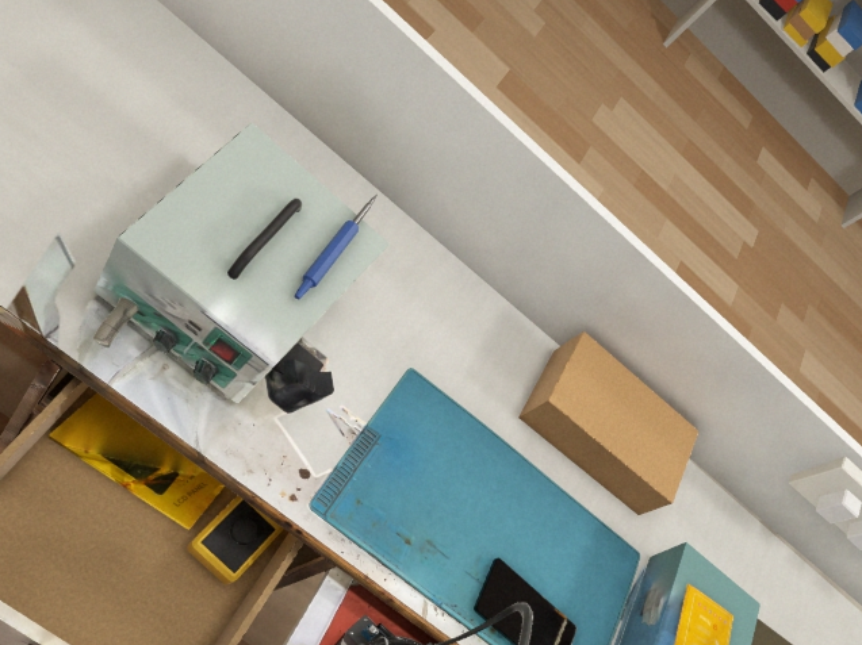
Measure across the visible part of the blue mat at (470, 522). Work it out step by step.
True span ≈ 44.3 cm
Edges: (357, 436), (614, 631)
Span in pixels = √((614 − 357)² + (631 − 436)²) = 323 px
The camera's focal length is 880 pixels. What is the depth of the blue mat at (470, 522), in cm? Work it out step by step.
Distance = focal length × true span / span in pixels = 880 × 44.3 / 323 = 120.7 cm
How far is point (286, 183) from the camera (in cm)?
100.1
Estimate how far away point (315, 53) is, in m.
1.113
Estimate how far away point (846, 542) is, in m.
1.413
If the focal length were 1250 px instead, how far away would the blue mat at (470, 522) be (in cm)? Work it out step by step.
Distance = focal length × true span / span in pixels = 1250 × 44.3 / 323 = 171.4 cm
